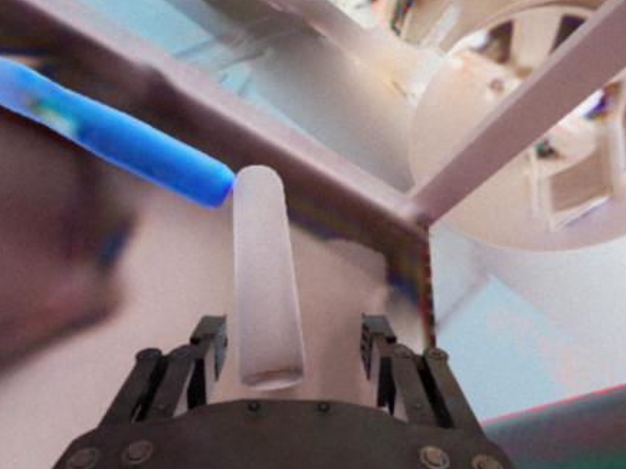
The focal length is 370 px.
Depth of the grey-brown cylinder located at [261, 284] from the viewer?
(A) 10.8 cm (B) 19.3 cm (C) 62.1 cm (D) 34.6 cm
B
Work out how far point [125, 246] is from the camera's viewpoint.
(A) 20.1 cm (B) 44.1 cm (C) 9.2 cm
A
How far does point [177, 94] lie from the point of view of this shot?
(A) 4.1 cm (B) 7.6 cm (C) 14.1 cm (D) 26.1 cm
D
Work out how far point [177, 94] is from the grey-brown cylinder located at [261, 284].
(A) 31.1 cm (B) 16.0 cm
B
Is point [173, 220] nearer than 9 cm to the camera or not?
(A) Yes (B) No
B
At what distance from the camera does point [274, 225] appear?
(A) 21.8 cm (B) 10.1 cm
A
is point [108, 160] further away than 40 cm from cam
(A) No (B) Yes
A
